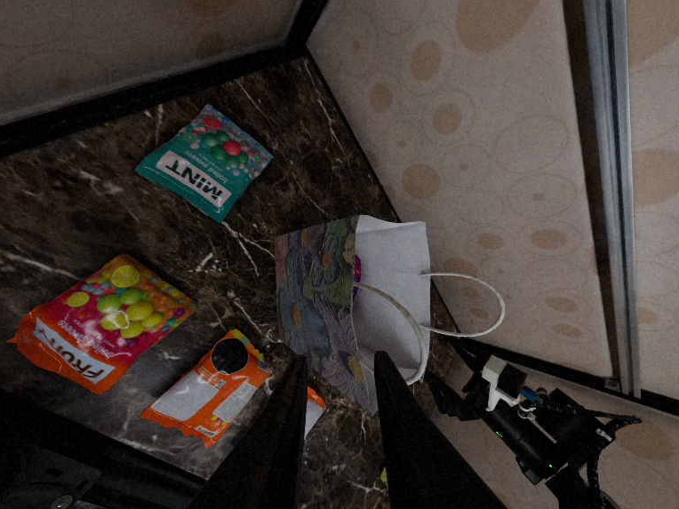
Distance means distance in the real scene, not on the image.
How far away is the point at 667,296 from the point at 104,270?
96.0 cm

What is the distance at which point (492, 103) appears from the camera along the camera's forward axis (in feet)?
1.234

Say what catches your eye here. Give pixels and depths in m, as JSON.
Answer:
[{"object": "paper bag", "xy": [317, 335], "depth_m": 0.276}]

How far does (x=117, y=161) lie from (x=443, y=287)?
92.3cm

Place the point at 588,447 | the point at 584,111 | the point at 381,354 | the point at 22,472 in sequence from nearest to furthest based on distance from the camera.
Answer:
the point at 381,354, the point at 22,472, the point at 588,447, the point at 584,111

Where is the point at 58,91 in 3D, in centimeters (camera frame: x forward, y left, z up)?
(28.3, 38.8, 22.5)

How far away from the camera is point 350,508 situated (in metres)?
0.526

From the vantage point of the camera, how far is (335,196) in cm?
51.5

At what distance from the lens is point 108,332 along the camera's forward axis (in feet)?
0.853

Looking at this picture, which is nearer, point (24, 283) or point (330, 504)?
point (24, 283)

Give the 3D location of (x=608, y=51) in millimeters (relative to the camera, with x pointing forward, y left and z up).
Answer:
(257, -336, 254)

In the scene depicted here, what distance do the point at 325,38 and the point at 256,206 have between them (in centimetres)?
42.0

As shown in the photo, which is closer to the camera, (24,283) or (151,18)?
(24,283)

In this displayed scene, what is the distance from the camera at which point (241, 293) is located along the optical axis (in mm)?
386

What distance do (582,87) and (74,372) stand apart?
801mm

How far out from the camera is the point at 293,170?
0.451 metres

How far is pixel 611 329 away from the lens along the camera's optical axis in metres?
0.515

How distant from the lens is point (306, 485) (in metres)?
0.456
